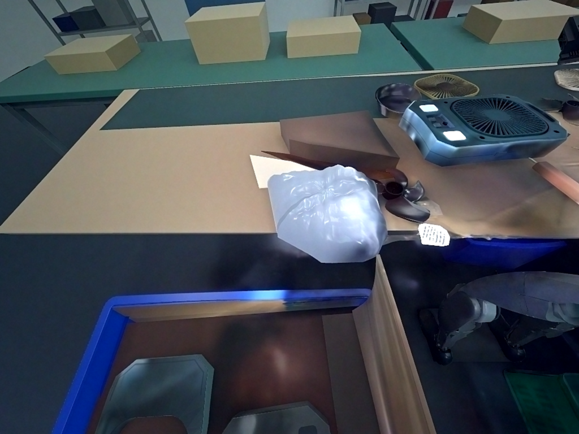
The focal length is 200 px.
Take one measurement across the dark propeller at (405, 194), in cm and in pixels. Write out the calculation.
True span: about 8.8 cm
Edge pixels: (385, 207), (422, 185)
Span in pixels = sqrt((422 - 385)^2 + (207 - 185)^2) = 43 px
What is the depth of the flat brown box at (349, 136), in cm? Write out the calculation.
True span: about 25.8 cm
Edge pixels: (279, 124), (389, 143)
Span in pixels = sqrt((389 - 279)^2 + (143 - 124)^2) = 112 px
Depth = focal length * true span / span in pixels = 200 * 25.8 / 112 = 46.1 cm
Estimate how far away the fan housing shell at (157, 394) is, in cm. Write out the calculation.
True span: about 21.1 cm
Edge pixels: (108, 394), (210, 394)
Span in pixels = 210 - 108 = 102 px
Depth = focal length * true span / span in pixels = 200 * 21.1 / 102 = 41.4 cm
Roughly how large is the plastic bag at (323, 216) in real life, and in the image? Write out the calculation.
True span: about 18.6 cm
Edge pixels: (275, 223), (379, 209)
Span in pixels = sqrt((379 - 275)^2 + (223 - 209)^2) = 105 px
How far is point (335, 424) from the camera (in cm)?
38.8
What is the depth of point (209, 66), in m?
0.903
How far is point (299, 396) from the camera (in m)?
0.414
